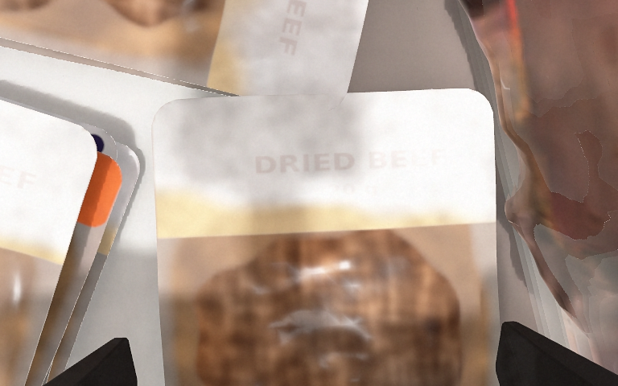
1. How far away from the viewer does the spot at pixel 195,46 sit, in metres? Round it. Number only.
0.12
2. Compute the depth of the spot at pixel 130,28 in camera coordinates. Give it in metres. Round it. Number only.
0.12
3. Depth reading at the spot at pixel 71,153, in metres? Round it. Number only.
0.12
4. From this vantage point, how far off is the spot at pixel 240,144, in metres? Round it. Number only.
0.12
